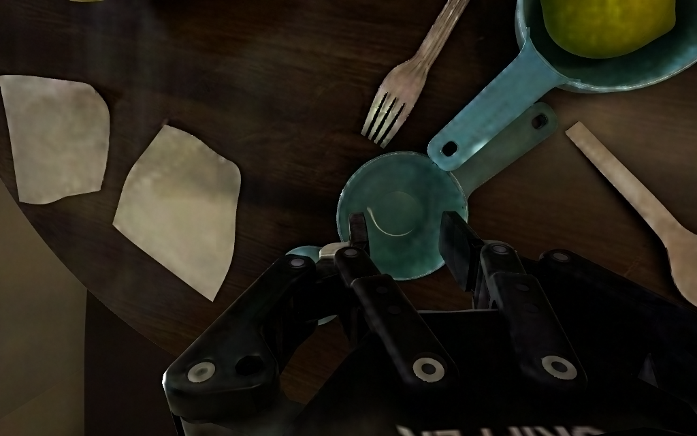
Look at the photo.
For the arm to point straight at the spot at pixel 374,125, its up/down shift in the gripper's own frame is 35 millimeters up.
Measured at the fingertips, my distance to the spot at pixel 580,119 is 147 millimeters.
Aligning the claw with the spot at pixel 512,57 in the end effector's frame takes 82 millimeters right and 78 millimeters up.
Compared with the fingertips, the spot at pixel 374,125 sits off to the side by 4 millimeters left.
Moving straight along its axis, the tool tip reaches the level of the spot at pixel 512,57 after 87 millimeters.
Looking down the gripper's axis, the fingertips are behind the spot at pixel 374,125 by 97 millimeters.
